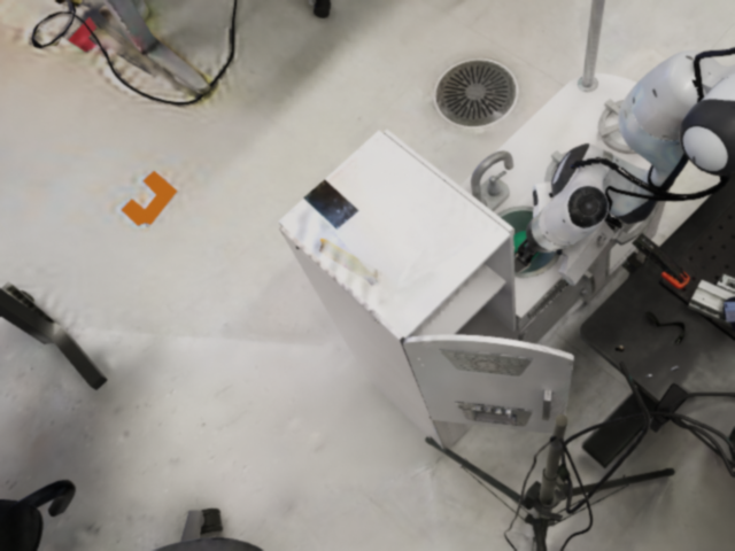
### Let me know the depth of the white door at (x=481, y=366).
About 1.29 m.

### Guess how far the faucet spout at (x=474, y=187) is from the lens.
About 1.66 m.

### How far back from the lens is the spot at (x=457, y=397)?
About 1.49 m.

### Find the real distance, not the image one, between the white door at (x=481, y=366) and the faucet spout at (x=474, y=187).
About 0.49 m.

### distance from camera to the spot at (x=730, y=338)?
About 1.31 m.

